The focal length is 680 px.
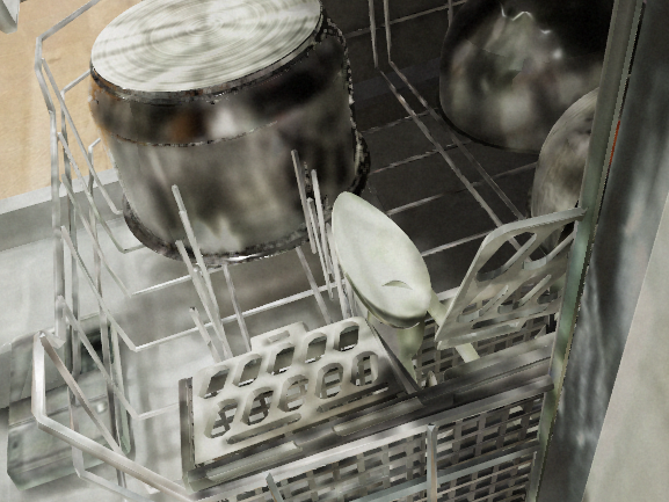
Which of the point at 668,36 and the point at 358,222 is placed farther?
the point at 358,222

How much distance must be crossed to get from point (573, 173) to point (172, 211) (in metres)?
0.30

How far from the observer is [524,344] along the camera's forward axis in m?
0.28

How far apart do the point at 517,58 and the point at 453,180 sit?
20.9 cm

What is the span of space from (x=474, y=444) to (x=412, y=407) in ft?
0.20

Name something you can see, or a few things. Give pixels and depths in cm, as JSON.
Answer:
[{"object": "dishwasher rack", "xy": [0, 7], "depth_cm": 13.7}, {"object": "serving spoon", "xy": [385, 252], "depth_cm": 34.8}, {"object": "cutlery basket", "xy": [202, 450], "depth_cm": 26.4}]

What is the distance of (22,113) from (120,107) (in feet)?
3.09

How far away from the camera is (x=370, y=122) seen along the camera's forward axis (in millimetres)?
847

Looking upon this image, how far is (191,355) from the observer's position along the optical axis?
60.3cm

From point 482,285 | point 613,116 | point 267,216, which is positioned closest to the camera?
point 613,116

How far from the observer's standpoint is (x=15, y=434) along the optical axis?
53.4 centimetres

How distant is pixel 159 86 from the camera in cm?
48.3

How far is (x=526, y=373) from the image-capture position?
0.892ft

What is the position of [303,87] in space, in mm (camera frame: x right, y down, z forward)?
(-23, -121, 502)

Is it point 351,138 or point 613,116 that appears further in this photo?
point 351,138

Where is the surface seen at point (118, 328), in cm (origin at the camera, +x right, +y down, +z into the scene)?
(-16.2, 5.8, 49.9)

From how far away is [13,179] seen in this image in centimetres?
115.0

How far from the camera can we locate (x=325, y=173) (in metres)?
0.55
